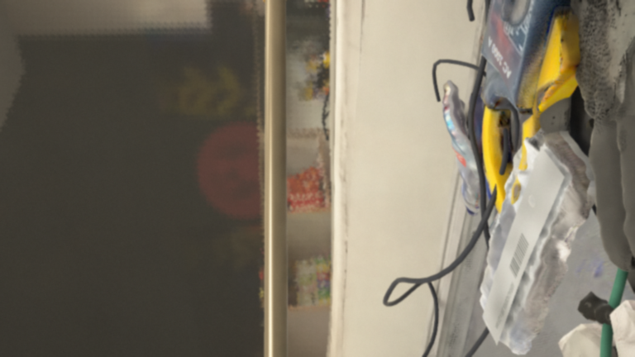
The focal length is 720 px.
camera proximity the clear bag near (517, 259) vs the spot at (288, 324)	The clear bag near (517, 259).
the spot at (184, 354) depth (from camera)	105.8 centimetres.
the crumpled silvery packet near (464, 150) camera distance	53.4 centimetres.
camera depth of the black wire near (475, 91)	50.6 centimetres.
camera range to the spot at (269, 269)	11.1 centimetres.
